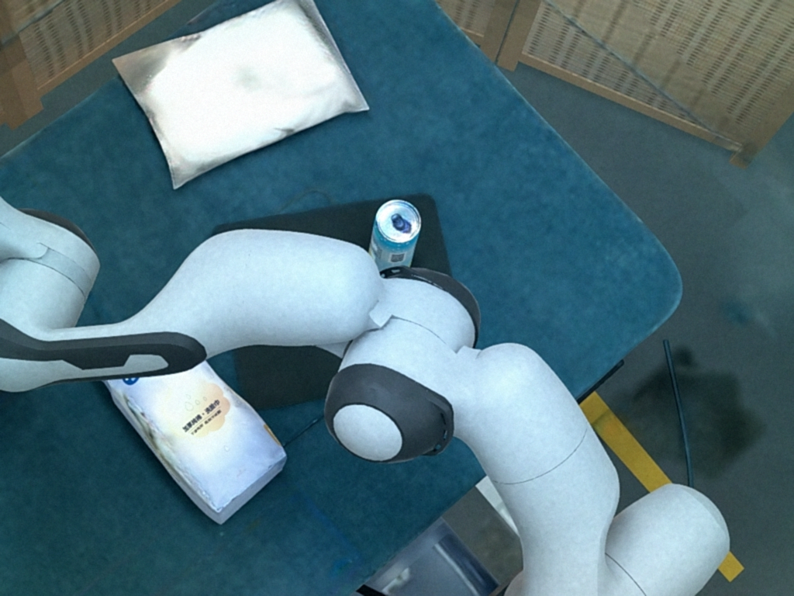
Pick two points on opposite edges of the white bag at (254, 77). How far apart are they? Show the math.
True size ≈ 26.8 cm
Opposite edges: (149, 121), (336, 44)
Apparent size = √((336 − 149)² + (121 − 44)²) = 202 px
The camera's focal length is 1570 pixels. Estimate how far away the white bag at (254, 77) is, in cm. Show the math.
Distance from the camera = focal length × true size / apparent size = 1570 × 26.8 / 202 = 208.3 cm
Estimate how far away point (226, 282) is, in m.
1.468
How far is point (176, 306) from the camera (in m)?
1.480
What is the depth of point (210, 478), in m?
1.821
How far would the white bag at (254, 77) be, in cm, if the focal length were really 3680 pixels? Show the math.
Distance from the camera = focal length × true size / apparent size = 3680 × 26.8 / 202 = 488.2 cm
